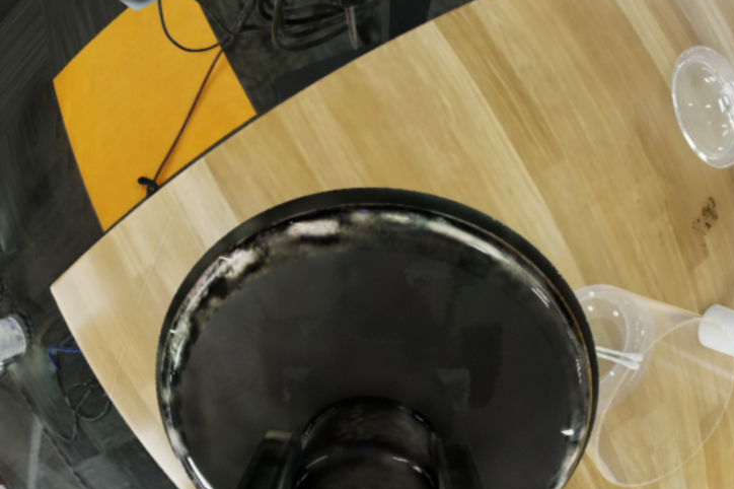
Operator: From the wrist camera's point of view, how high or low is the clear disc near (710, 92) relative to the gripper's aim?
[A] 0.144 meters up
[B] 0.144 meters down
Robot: [A]
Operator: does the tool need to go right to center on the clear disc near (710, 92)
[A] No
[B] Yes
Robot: [B]
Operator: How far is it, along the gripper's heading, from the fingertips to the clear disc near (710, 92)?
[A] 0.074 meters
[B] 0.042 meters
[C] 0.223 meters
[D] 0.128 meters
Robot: [D]
